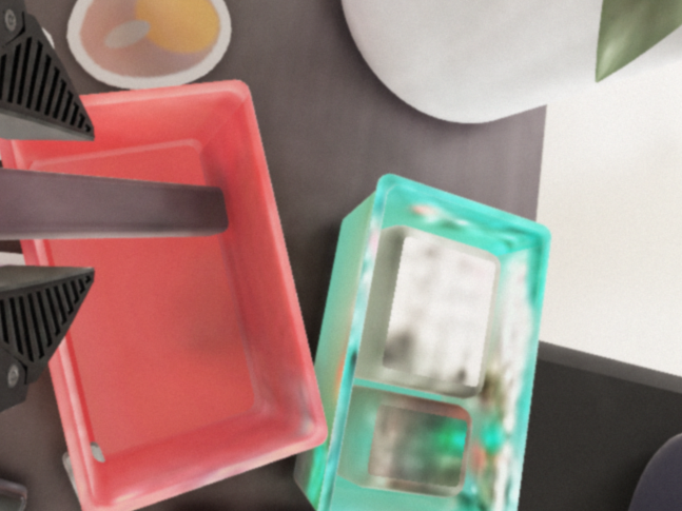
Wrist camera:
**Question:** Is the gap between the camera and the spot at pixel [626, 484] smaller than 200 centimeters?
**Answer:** Yes.

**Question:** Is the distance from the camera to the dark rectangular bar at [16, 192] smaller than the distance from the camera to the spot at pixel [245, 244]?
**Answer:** Yes.

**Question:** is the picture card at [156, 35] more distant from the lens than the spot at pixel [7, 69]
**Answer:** Yes.

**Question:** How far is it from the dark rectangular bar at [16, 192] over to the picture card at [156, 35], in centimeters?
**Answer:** 13.0

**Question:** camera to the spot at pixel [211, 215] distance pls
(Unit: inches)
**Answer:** 11.0

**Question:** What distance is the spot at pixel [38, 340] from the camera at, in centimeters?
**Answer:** 16.6

